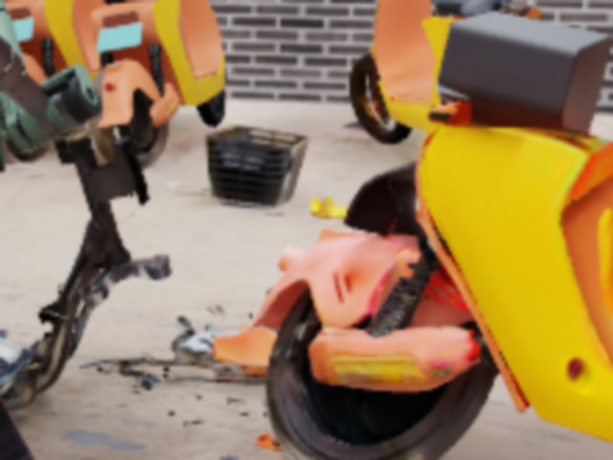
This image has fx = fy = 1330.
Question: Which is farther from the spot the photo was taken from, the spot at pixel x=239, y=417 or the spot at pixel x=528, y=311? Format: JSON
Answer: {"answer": "spot at pixel x=239, y=417"}

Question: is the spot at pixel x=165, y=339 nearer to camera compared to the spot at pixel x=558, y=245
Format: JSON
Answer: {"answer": false}

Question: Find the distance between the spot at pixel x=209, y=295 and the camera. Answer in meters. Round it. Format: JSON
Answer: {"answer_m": 3.4}

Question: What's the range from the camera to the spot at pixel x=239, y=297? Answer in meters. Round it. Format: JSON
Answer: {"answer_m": 3.4}

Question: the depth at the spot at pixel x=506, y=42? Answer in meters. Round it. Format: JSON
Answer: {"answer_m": 2.1}

